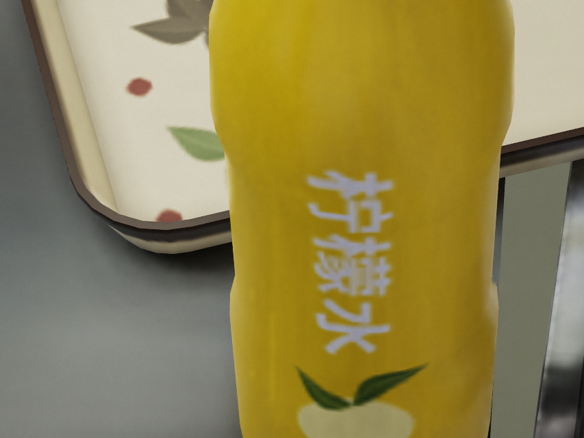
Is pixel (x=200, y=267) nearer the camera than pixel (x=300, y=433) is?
no
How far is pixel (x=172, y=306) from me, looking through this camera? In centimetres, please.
52 centimetres
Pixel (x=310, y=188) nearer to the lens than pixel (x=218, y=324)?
yes
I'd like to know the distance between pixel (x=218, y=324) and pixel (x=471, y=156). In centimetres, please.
15 centimetres
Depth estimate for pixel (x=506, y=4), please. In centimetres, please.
38 centimetres
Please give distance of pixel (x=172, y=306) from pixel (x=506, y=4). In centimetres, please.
17 centimetres
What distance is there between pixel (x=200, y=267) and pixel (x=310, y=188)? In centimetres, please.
15 centimetres
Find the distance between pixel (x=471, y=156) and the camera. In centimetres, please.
38 centimetres
